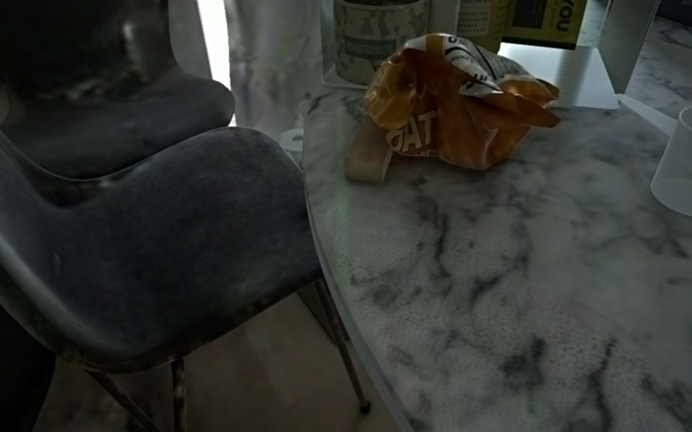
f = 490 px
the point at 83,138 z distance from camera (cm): 95.8
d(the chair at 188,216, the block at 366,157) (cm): 56.1
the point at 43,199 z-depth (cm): 74.7
